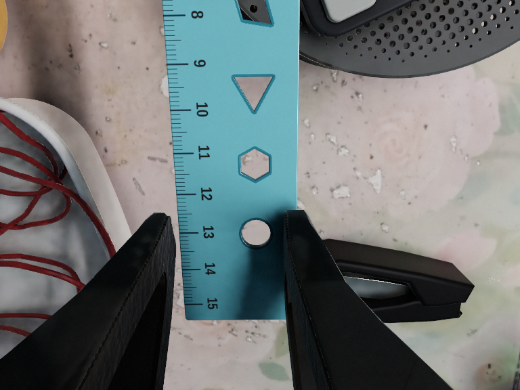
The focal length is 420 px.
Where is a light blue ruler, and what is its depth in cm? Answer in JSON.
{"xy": [208, 95], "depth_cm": 9.4}
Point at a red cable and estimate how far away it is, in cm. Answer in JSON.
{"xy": [47, 187], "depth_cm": 25.4}
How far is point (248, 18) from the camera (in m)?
0.238
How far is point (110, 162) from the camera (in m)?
0.266
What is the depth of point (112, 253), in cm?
20.1
